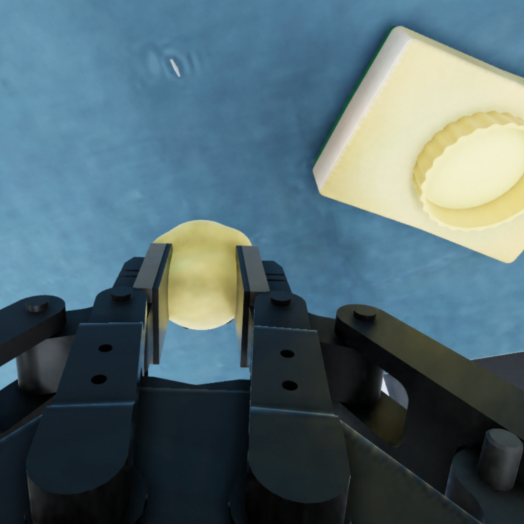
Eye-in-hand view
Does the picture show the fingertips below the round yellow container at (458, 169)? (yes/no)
Yes

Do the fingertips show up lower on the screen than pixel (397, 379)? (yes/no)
No

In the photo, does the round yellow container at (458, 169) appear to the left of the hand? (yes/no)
No

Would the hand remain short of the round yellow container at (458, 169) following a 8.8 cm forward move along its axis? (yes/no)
No

